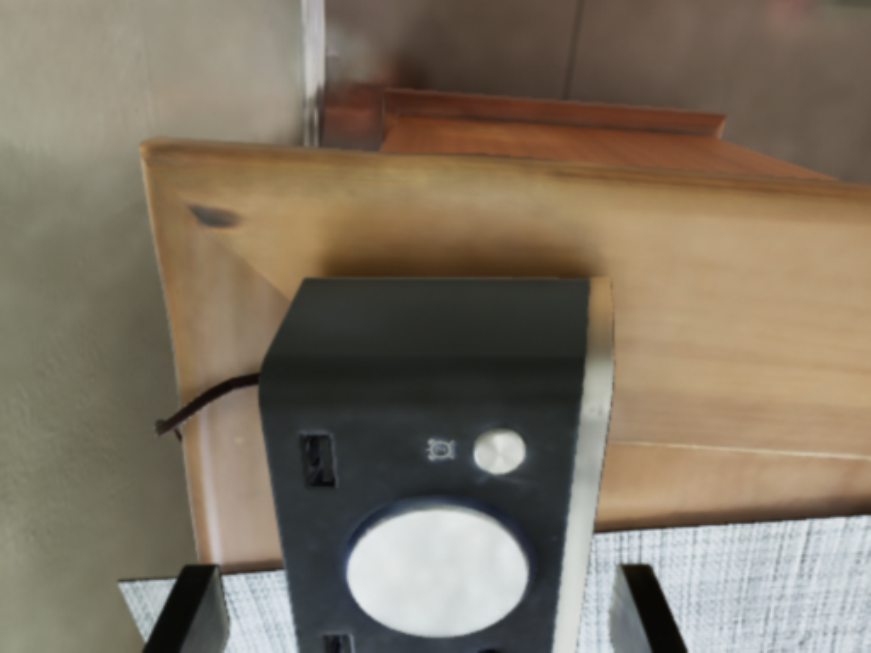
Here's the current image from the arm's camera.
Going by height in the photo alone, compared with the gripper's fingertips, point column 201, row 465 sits higher.
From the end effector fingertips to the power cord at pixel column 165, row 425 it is 98 millimeters.
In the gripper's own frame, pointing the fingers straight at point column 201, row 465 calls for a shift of 75 millimeters to the left and 19 millimeters down.
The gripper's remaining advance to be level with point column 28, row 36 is 138 millimeters.
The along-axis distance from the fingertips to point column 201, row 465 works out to 55 millimeters.
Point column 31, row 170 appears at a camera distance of 227 millimeters.
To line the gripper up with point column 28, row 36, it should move 146 millimeters to the left and 112 millimeters up.
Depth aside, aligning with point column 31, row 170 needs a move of 150 millimeters to the left and 66 millimeters up.
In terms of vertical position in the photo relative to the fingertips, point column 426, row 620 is further down.
